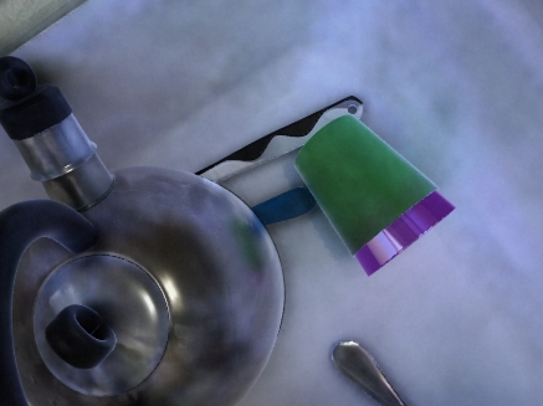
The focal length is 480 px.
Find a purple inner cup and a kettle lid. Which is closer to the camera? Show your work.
Purple inner cup: at (403, 237), depth ~ 30.5 cm
Kettle lid: at (119, 333), depth ~ 24.8 cm
Compare the depths: 24.8 < 30.5
Closer: kettle lid
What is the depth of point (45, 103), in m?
0.243
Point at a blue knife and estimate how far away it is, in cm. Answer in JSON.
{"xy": [287, 204], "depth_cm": 37.9}
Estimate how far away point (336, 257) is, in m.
0.383
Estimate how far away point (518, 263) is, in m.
0.333
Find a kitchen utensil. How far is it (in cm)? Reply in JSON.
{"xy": [251, 155], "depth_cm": 38.5}
